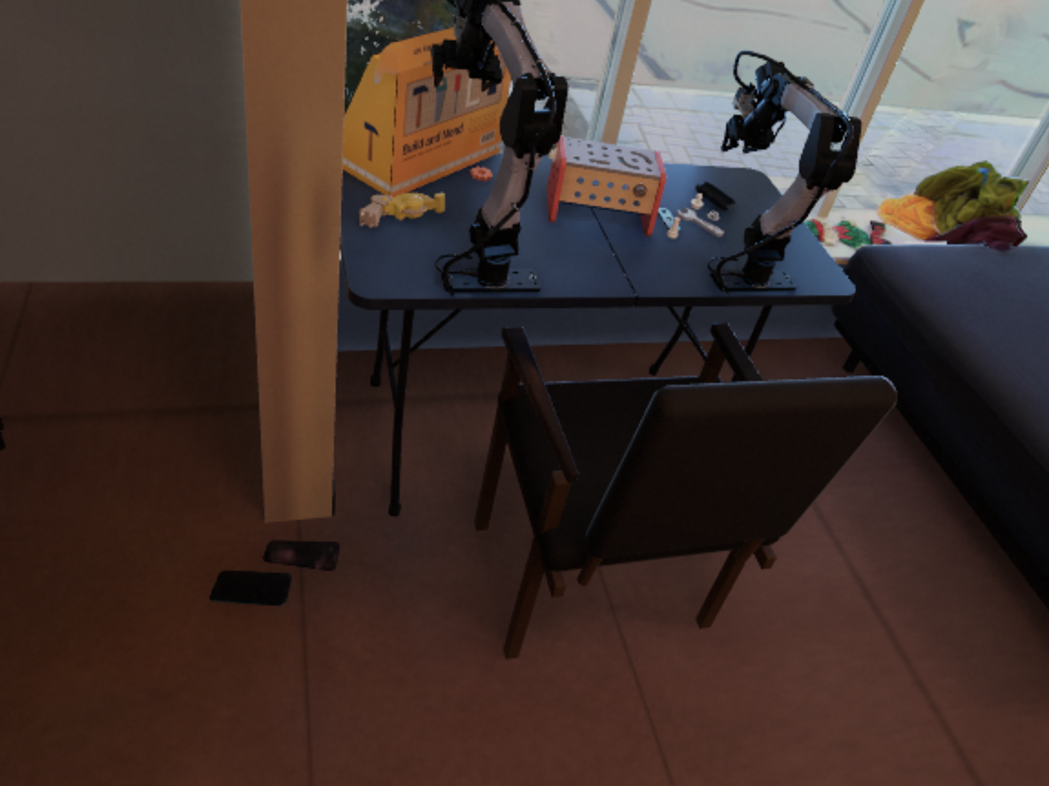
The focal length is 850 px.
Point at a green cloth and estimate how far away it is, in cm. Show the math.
Position in the image: (978, 185)
Opposite edges: (932, 204), (1026, 186)
Span in pixels = sqrt((1026 - 932)**2 + (204 - 186)**2) = 96 px
Real span ~ 33.5 cm
Depth = focal length * real span / span in pixels = 850 * 33.5 / 96 = 296.6 cm
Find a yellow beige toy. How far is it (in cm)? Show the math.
Position in the image: (415, 201)
Opposite edges: (359, 212), (445, 207)
Span in pixels = sqrt((445 - 359)**2 + (212 - 207)**2) = 86 px
Real span ~ 19.0 cm
Depth = focal length * real span / span in pixels = 850 * 19.0 / 86 = 187.8 cm
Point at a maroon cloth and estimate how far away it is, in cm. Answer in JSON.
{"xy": [991, 234], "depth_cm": 298.8}
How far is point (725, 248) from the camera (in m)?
2.045
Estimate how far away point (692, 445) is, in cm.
129.3
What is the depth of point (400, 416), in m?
2.026
